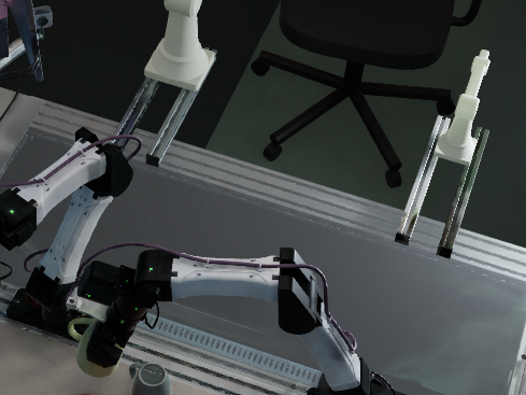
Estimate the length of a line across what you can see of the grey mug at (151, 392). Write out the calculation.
True size ~ 7.7 cm
Edges: (130, 392), (172, 392)
Apparent size = 172 - 130 = 42 px
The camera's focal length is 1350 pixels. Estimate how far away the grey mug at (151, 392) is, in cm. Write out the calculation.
Distance = focal length * true size / apparent size = 1350 * 7.7 / 42 = 247.5 cm
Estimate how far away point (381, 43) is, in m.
3.673
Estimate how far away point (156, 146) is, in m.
2.953
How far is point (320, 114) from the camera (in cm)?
401.5
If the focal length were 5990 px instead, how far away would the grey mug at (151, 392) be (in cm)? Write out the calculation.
Distance = focal length * true size / apparent size = 5990 * 7.7 / 42 = 1098.2 cm
